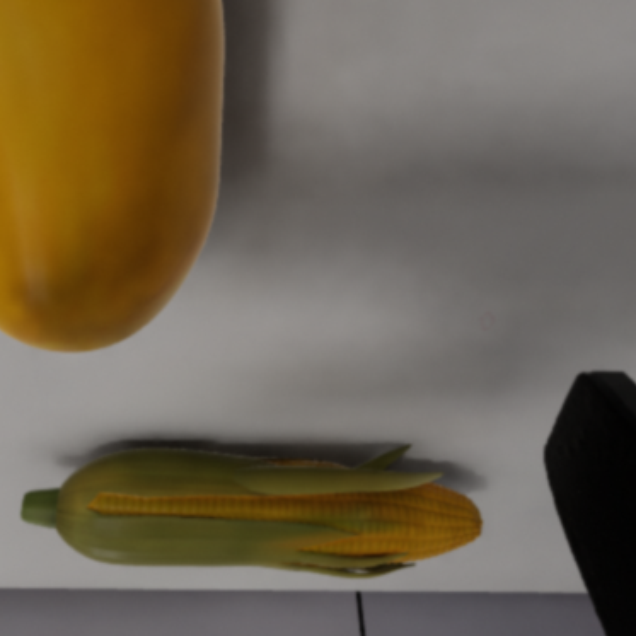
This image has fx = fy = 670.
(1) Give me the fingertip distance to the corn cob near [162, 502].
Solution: around 7.2 inches
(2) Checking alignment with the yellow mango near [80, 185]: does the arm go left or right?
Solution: left
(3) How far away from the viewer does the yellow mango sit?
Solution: around 4.3 inches
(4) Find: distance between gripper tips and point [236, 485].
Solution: around 7.2 inches
